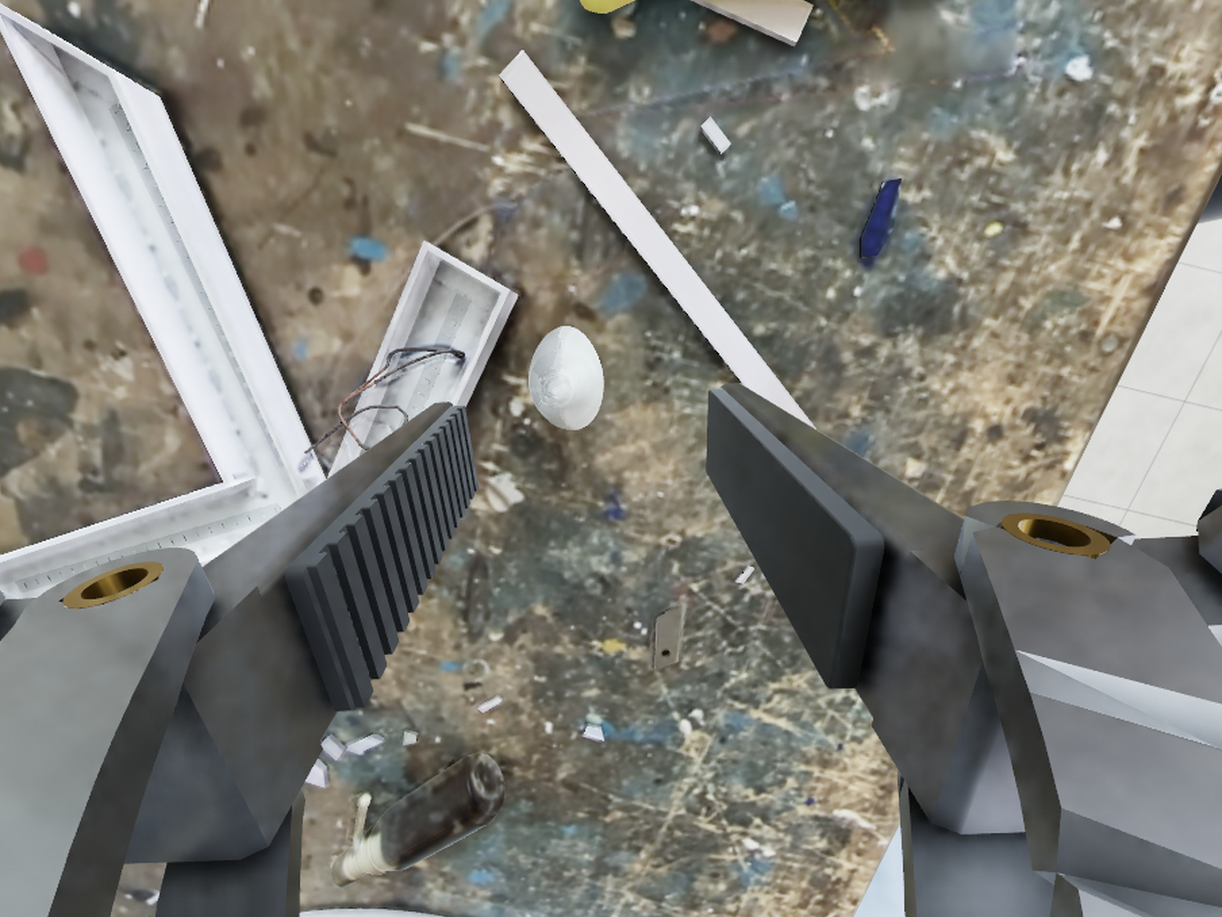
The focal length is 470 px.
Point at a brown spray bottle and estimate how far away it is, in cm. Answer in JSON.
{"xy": [399, 832], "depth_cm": 27.8}
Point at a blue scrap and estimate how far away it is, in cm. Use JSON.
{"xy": [882, 225], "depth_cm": 22.1}
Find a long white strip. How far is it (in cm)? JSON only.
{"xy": [523, 72], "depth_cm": 21.1}
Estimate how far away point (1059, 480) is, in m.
0.25
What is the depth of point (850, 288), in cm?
23.0
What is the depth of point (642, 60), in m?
0.21
